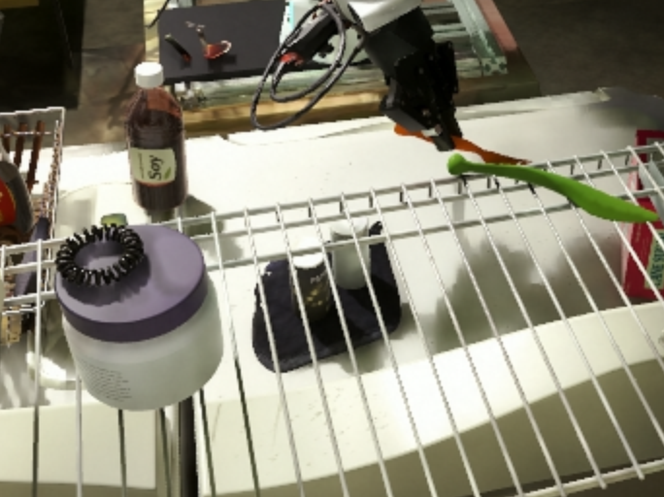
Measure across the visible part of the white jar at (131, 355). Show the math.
Real size ≈ 9.0 cm
Edge pixels: (77, 371), (222, 330)
Size in pixels = sqrt((222 - 77)^2 + (371 - 330)^2) = 151 px
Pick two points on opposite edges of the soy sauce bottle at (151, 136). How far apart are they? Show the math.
Real size ≈ 6.5 cm
Edge pixels: (126, 139), (184, 134)
Size in pixels = sqrt((184 - 126)^2 + (139 - 134)^2) = 58 px
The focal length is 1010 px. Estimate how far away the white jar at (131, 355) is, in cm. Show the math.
Distance = focal length * real size / size in pixels = 1010 * 9.0 / 151 = 60.2 cm
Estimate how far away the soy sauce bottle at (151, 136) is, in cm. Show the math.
Distance = focal length * real size / size in pixels = 1010 * 6.5 / 58 = 113.2 cm
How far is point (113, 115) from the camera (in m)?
2.866
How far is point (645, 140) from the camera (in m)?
1.138
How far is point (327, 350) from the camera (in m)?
1.065
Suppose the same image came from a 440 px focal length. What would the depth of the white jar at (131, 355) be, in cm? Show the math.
Distance = focal length * real size / size in pixels = 440 * 9.0 / 151 = 26.2 cm
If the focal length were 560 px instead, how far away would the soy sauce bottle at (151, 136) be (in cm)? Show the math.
Distance = focal length * real size / size in pixels = 560 * 6.5 / 58 = 62.8 cm
